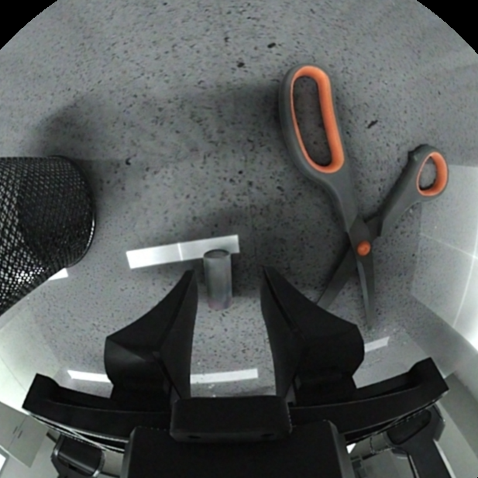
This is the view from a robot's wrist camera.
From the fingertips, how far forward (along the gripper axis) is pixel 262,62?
Along the tool axis, pixel 262,62 sits beyond the tool tip by 0.038 metres.
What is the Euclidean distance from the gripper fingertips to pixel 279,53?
Distance from the fingertips to pixel 279,53: 0.145 metres.
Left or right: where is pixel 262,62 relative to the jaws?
With the gripper as reference, pixel 262,62 sits to the right.
